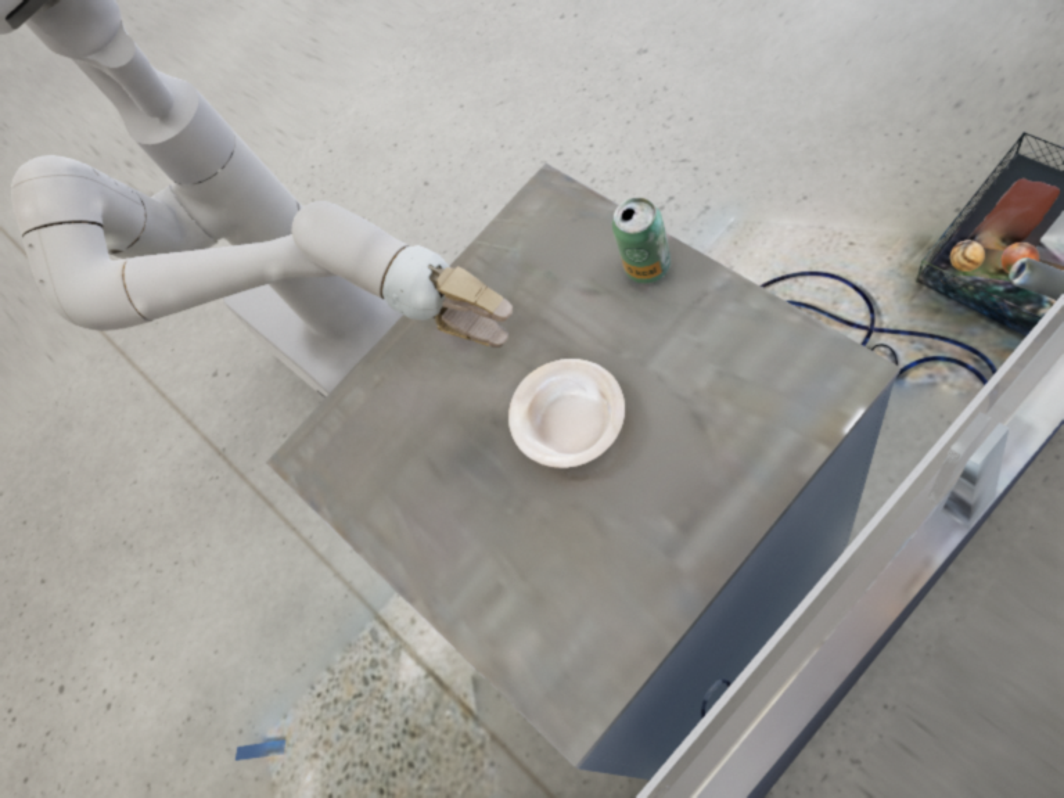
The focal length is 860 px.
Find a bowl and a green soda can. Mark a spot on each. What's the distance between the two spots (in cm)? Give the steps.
Bowl: at (547, 414), depth ≈ 114.6 cm
Green soda can: at (631, 219), depth ≈ 110.1 cm
Difference across the image ≈ 27.4 cm
Depth difference = 114.6 − 110.1 = 4.5 cm
Total distance = √(difference across the image² + depth difference²) = √(27.4² + 4.5²) = 27.8 cm
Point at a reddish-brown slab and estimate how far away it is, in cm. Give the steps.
Pixel: (1012, 219)
Edges: (989, 247), (1043, 182)
Span in pixels = √((1043 − 989)² + (247 − 182)²) = 85 px
Physical span ≈ 20.4 cm
Depth = focal length × physical span / span in pixels = 860 × 20.4 / 85 = 206.4 cm
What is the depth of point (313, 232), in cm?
111.2
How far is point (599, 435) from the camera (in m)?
1.113
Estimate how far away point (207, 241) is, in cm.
157.8
